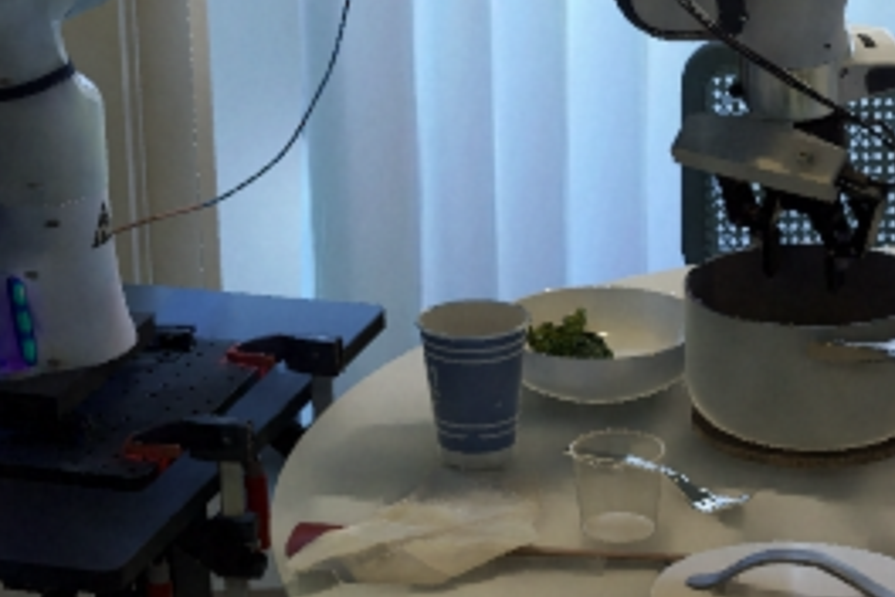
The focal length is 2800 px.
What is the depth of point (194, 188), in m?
3.58
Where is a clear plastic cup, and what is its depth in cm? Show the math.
Position in the image: (615, 456)
Edge pixels: (577, 486), (660, 486)
Apparent size = 660 - 577 = 83 px
True size ≈ 6.0 cm
Depth = focal length · true size / apparent size = 2800 · 6.0 / 83 = 202.4 cm
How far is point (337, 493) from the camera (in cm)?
215.9
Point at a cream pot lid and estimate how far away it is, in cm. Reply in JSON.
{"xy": [784, 581], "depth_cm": 193.6}
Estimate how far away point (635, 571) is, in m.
2.00
